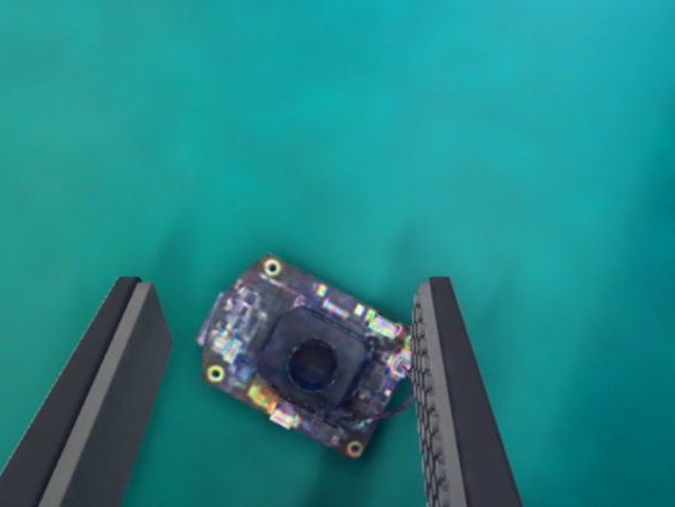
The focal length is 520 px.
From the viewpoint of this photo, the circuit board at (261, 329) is 142mm away.
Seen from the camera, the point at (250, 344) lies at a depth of 142mm.
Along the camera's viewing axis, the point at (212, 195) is 147mm out.
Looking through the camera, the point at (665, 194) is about 143mm away.
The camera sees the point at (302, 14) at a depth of 145mm.
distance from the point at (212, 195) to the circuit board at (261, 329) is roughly 40mm
